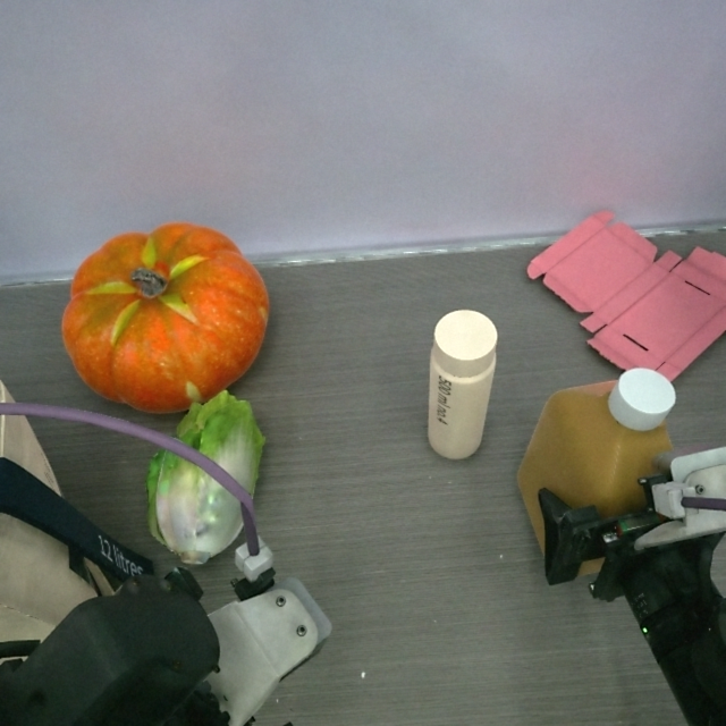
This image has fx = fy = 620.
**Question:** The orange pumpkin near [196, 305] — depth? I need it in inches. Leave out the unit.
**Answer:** 26.2

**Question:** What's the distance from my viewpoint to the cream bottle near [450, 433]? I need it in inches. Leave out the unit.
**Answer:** 25.0

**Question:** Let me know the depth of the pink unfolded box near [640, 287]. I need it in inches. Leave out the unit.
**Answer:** 31.3

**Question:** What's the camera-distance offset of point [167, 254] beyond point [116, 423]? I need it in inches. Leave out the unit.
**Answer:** 15.6

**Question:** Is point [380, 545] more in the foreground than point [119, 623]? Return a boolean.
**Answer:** False

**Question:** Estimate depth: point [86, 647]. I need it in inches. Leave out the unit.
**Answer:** 9.7

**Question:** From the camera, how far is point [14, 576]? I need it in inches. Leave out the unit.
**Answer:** 16.8

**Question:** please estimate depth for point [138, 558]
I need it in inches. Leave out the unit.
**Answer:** 24.1

